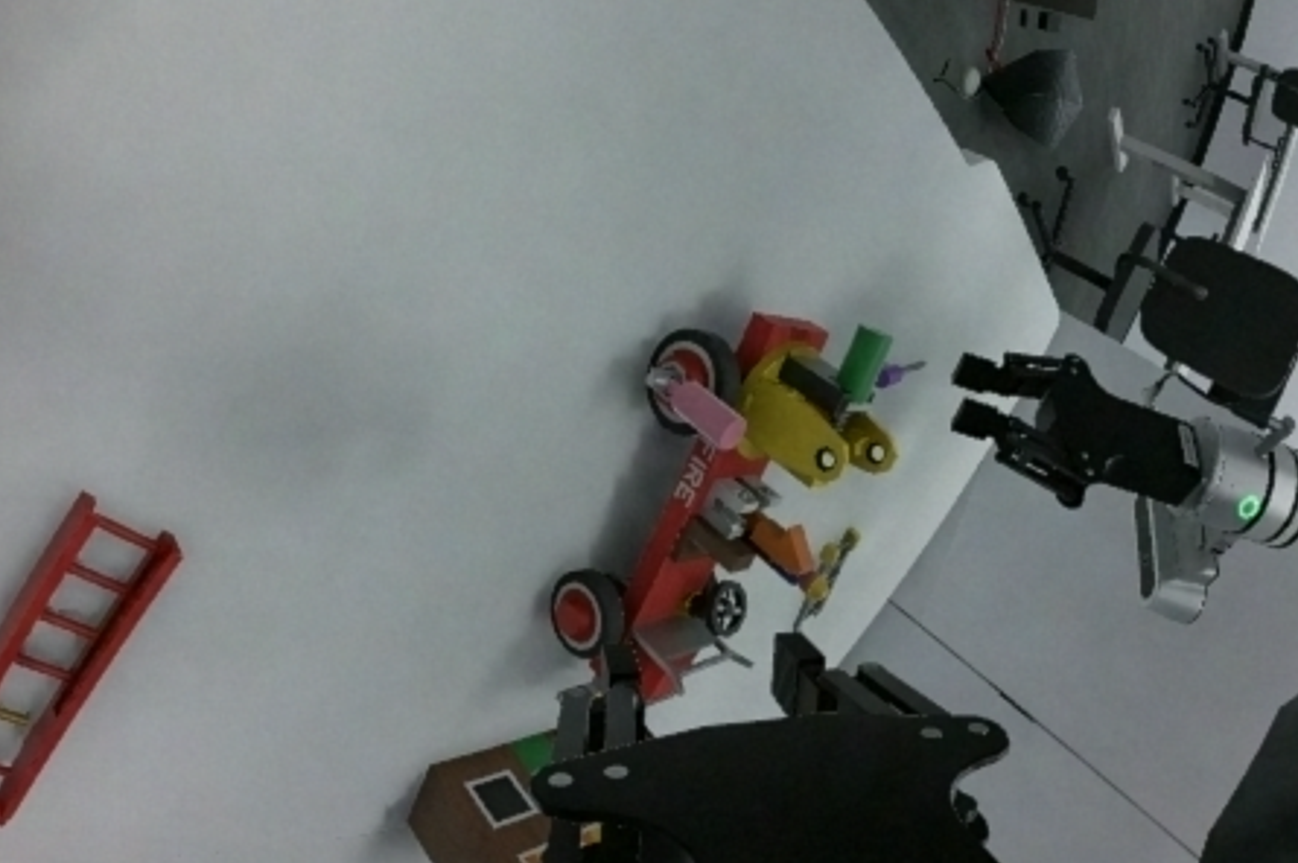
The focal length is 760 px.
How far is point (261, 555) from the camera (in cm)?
28.1
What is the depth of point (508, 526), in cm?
35.5
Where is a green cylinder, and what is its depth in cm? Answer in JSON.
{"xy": [864, 374], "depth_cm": 30.3}
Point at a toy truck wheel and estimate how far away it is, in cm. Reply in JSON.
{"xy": [596, 599], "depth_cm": 37.3}
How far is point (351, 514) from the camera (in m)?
0.297
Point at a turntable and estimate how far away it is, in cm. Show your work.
Location: (789, 412)
Endpoints: (777, 463), (850, 390)
Apparent size = √((850 − 777)² + (463 − 390)²) = 103 px
Real size ≈ 4.4 cm
Depth = focal length × real size / apparent size = 760 × 4.4 / 103 = 32.5 cm
